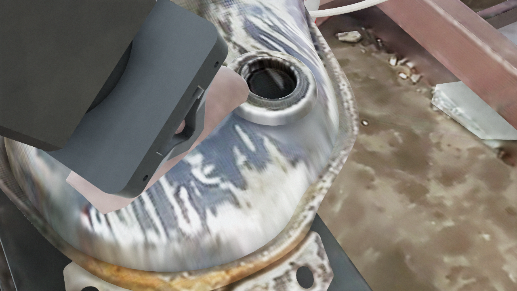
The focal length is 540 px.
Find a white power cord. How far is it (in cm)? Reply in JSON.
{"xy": [319, 13], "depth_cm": 57.8}
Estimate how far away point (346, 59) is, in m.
0.832
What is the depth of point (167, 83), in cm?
17.6
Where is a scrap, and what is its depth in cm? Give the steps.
Position in the image: (349, 35)
Opposite edges: (338, 36), (362, 36)
Size in the image = 362 - 338 = 24 px
Actual size ≈ 4.0 cm
Distance from the camera = focal length · actual size / size in the image = 540 · 4.0 / 24 = 90.0 cm
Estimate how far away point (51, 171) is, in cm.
33.0
